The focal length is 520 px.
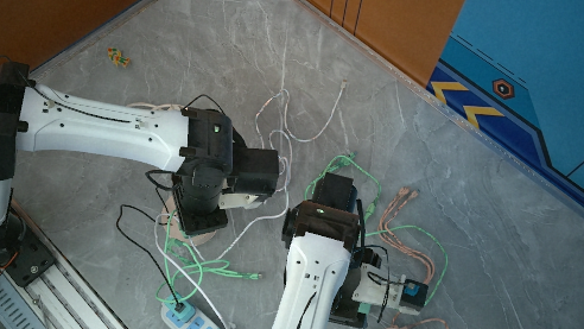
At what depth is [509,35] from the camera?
2.827ft

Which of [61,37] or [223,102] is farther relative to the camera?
[61,37]

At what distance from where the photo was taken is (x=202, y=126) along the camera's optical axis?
63.1 centimetres

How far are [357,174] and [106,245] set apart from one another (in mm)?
473

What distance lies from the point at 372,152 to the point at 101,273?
0.54m

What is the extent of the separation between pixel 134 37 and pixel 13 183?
38.9 centimetres

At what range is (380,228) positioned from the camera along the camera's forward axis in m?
0.94

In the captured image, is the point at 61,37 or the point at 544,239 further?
the point at 61,37

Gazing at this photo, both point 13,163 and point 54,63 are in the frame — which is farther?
point 54,63

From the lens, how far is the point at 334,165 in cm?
98.9

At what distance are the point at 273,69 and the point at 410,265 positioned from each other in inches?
19.00

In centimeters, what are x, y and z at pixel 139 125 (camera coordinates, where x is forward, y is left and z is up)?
(59.1, 17.4, 4.5)

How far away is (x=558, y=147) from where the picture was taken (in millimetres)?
947

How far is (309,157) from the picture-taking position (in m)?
1.00

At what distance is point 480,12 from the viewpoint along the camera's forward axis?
87.5cm

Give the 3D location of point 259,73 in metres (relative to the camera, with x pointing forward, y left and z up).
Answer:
(1.082, 0.068, 0.190)

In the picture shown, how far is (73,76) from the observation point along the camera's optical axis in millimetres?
1072
